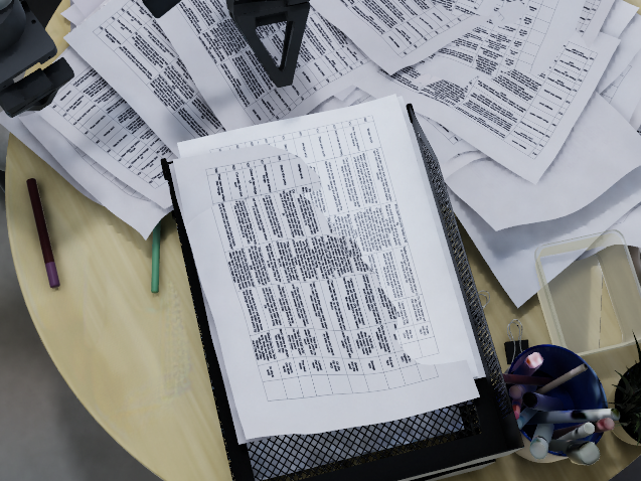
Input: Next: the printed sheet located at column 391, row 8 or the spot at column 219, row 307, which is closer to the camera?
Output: The spot at column 219, row 307.
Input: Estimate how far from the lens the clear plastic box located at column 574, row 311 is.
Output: 1.27 metres.
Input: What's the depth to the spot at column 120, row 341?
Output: 1.24 metres.
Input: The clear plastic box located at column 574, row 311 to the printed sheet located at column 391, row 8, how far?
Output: 0.38 metres.
